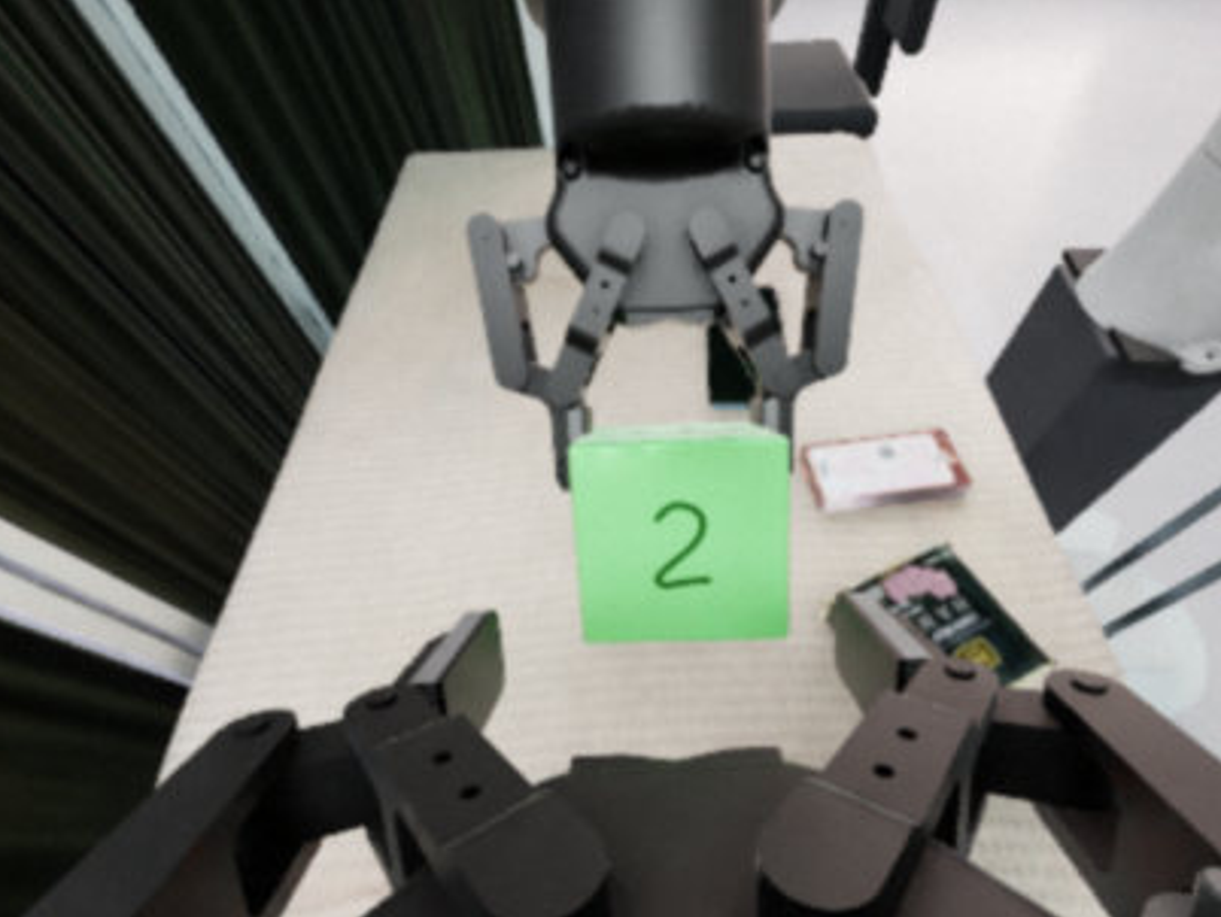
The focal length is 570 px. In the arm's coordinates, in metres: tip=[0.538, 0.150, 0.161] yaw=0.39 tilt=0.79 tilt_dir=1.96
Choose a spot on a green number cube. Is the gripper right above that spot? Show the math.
Green number cube: pixel (712, 529)
Where the gripper would land: (673, 761)
Offset right in the picture ≈ 0.016 m
Offset up in the picture ≈ 0.038 m
Picture right, in the arm's axes = (cos(yaw), sin(yaw)) = (cos(0.39), sin(0.39)) = (0.925, 0.380)
Picture up, in the arm's axes = (-sin(yaw), cos(yaw)) = (-0.380, 0.925)
Move = offset right × picture right + offset up × picture up = 0.016 × (0.925, 0.380) + 0.038 × (-0.380, 0.925) = (0.000, 0.041) m
Goal = tip + move = (0.538, 0.150) + (0.000, 0.041) = (0.538, 0.191) m
Length of the move = √(0.000² + 0.041²) = 0.041 m
Lined up (within 0.02 m)? 0.041 ≥ 0.02, so no
